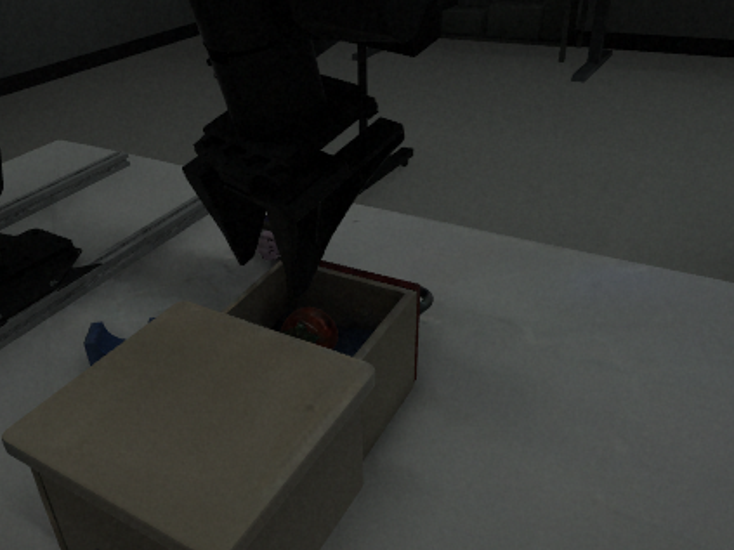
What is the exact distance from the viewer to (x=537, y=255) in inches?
27.36

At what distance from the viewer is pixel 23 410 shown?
497mm

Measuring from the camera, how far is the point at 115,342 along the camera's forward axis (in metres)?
0.55

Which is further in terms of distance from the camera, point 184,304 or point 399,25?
point 184,304

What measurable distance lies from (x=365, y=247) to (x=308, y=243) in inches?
12.24

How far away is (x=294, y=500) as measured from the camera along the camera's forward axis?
0.34 m

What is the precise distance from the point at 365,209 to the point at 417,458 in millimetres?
395

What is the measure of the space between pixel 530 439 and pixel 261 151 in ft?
0.90

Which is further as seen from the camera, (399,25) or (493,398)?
(493,398)

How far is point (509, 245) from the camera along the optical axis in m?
0.71

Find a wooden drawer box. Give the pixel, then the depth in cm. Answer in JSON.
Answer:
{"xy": [191, 486], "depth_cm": 30.4}

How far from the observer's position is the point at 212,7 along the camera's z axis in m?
0.32

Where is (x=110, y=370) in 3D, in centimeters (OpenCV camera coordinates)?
(-15.0, 5.6, 37.6)

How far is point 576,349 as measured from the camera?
563 millimetres

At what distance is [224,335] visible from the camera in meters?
0.40

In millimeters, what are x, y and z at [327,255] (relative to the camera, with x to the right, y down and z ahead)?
(-43, -20, 700)

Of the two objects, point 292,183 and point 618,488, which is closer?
point 292,183

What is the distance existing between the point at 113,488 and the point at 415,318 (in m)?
0.25
